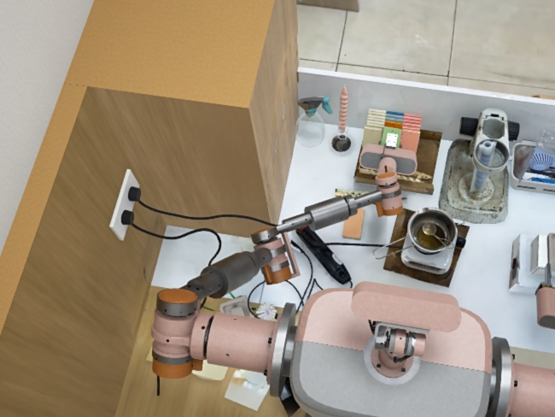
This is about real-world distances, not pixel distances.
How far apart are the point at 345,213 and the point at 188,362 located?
538 mm

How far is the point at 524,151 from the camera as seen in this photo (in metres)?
1.84

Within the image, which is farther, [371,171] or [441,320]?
[371,171]

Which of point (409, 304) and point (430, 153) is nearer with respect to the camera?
point (409, 304)

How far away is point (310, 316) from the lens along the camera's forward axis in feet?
3.63

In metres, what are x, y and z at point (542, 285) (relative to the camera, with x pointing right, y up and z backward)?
(0.619, -0.180, -1.549)

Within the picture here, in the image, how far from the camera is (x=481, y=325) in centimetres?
108.3

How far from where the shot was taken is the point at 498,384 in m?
1.08

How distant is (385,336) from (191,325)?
37.8 centimetres

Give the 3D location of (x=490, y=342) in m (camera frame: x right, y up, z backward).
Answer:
(0.346, -0.217, -1.078)

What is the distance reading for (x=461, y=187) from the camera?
6.216 ft

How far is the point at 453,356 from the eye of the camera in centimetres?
106.4

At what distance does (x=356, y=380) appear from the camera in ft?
3.48

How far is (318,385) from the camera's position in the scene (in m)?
1.06

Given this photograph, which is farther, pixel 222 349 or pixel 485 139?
pixel 485 139

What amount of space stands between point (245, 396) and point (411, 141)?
0.84 meters

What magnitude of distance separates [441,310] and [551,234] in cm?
88.6
